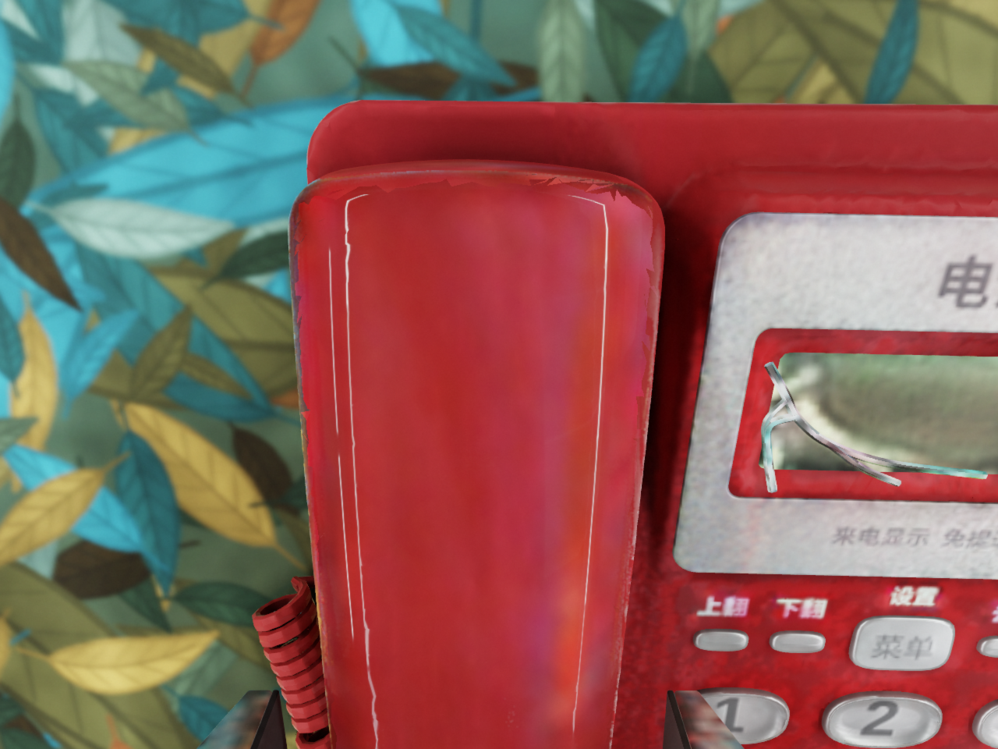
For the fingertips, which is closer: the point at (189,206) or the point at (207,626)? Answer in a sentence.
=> Of the point at (189,206) and the point at (207,626), the one with less distance to the fingertips is the point at (207,626).
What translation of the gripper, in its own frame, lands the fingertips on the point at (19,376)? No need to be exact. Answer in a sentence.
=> In the tool frame, the point at (19,376) is offset from the fingertips by 0.11 m left, 0.04 m up and 0.07 m forward.
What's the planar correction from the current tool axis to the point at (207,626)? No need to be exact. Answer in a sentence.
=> Aligning the claw with the point at (207,626) in gripper coordinates takes 0.07 m left and 0.03 m down.
